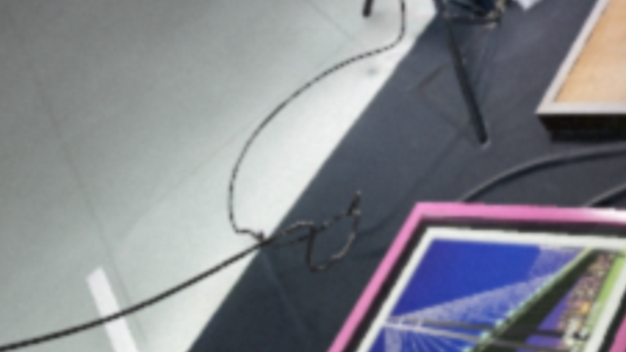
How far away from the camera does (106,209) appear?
243.0 cm

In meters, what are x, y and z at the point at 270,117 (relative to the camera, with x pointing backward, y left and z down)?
(-2.288, 0.079, -0.109)

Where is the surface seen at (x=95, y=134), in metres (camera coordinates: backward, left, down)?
(-2.697, 0.463, -0.091)

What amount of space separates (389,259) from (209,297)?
0.421m

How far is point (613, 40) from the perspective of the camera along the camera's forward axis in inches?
69.50

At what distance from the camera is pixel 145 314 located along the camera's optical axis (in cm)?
209.0

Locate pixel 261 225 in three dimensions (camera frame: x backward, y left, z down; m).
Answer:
(-2.064, 0.084, 0.083)

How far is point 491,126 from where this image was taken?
1.868 metres

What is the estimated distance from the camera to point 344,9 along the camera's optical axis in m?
2.420

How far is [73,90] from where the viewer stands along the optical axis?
293.7 centimetres

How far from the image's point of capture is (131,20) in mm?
3028

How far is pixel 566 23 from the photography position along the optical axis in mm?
1935

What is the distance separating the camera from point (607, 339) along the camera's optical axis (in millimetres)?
1367

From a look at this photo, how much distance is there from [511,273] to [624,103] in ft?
1.004
